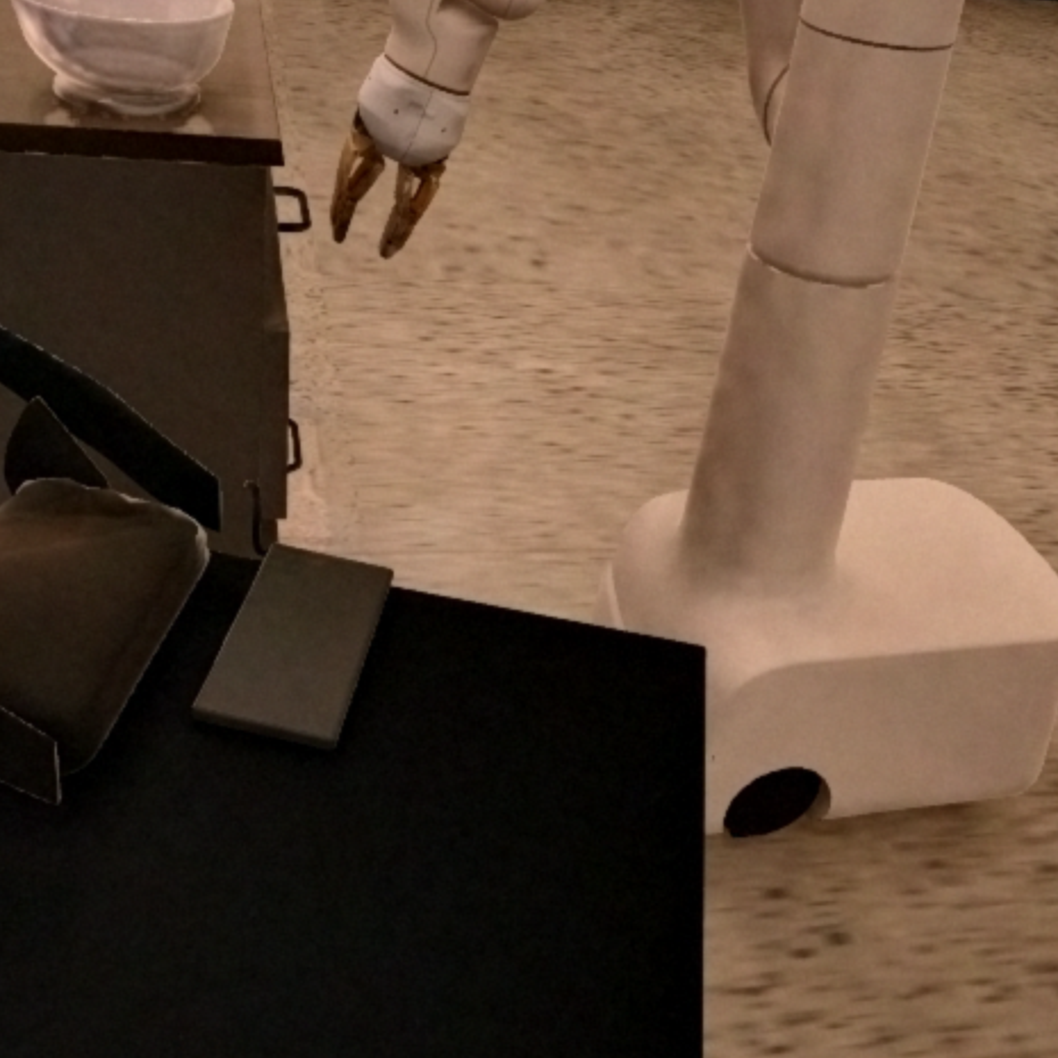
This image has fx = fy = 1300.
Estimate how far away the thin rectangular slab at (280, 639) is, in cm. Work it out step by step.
Actual span ~ 7.4 cm
Edge pixels: (234, 623), (361, 667)
Apparent span = sqrt((361 - 234)**2 + (667 - 623)**2) = 134 px
Depth = focal length * actual span / apparent span = 1300 * 7.4 / 134 = 71.8 cm
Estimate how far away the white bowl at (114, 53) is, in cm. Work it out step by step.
Actual span ~ 11.1 cm
Edge pixels: (23, 30), (220, 52)
Apparent span = sqrt((220 - 23)**2 + (52 - 30)**2) = 198 px
Depth = focal length * actual span / apparent span = 1300 * 11.1 / 198 = 72.9 cm
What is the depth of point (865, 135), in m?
1.16
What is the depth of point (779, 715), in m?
1.40
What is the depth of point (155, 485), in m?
0.71
